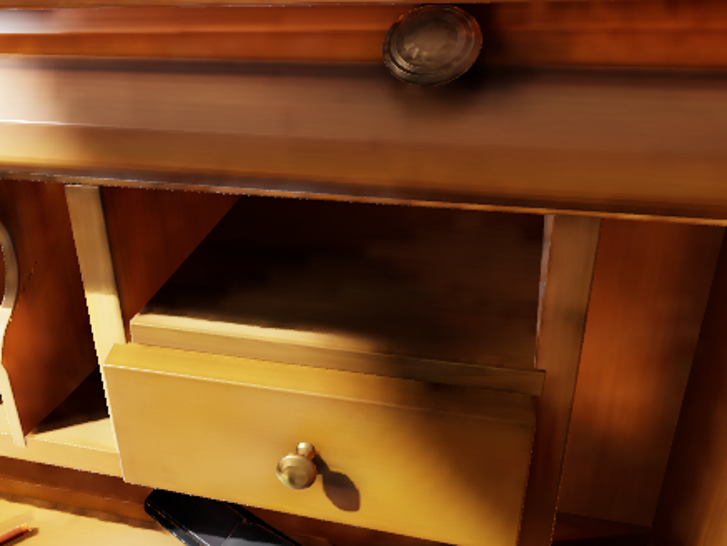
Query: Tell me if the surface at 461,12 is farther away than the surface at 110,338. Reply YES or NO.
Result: NO.
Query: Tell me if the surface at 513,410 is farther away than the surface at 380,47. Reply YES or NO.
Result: YES.
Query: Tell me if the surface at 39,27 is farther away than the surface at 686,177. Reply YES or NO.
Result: YES.
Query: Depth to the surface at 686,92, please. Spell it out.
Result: Two hundred sixty-two millimetres.
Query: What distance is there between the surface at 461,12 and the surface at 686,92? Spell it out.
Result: Seventy millimetres.
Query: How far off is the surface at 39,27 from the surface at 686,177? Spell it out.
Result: Two hundred twenty-eight millimetres.
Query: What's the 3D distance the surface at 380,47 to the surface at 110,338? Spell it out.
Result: Two hundred eleven millimetres.
